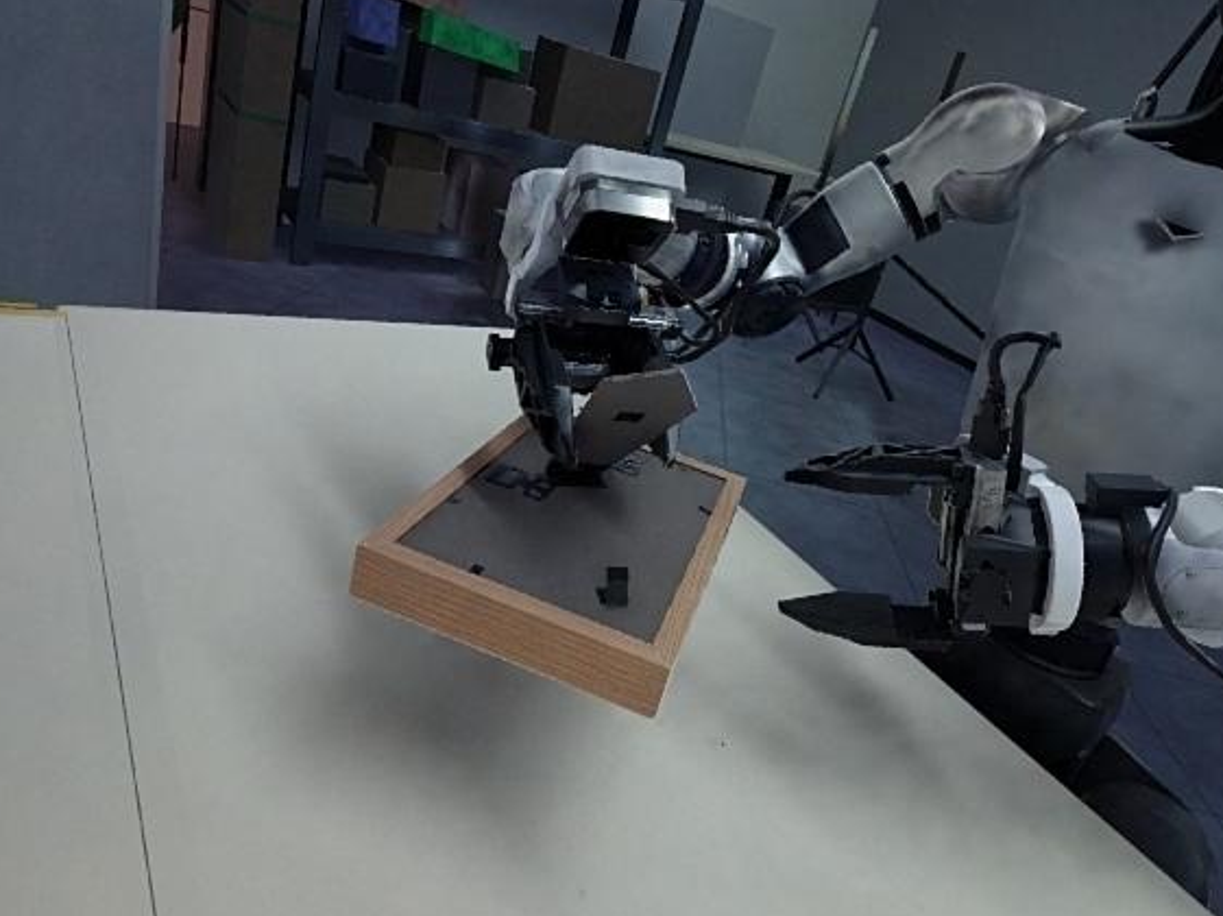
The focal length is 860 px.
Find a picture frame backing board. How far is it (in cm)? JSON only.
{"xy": [626, 507], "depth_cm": 38.7}
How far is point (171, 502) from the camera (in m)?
0.456
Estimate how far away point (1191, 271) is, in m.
0.459
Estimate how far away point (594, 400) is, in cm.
31.8
